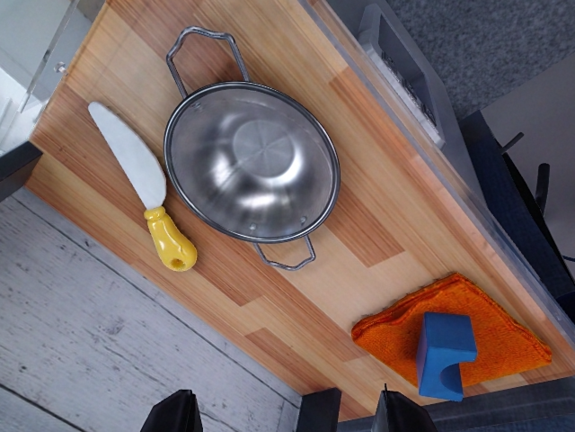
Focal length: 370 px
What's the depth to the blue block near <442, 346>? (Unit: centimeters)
23.4 centimeters.

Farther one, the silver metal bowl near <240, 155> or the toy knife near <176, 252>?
The toy knife.

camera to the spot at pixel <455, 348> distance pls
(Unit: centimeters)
23.2 centimeters.

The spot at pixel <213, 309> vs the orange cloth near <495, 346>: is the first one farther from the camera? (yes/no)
Yes.

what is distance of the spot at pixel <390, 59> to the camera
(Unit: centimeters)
30.0 centimeters.

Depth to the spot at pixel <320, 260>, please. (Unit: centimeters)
26.6 centimeters.

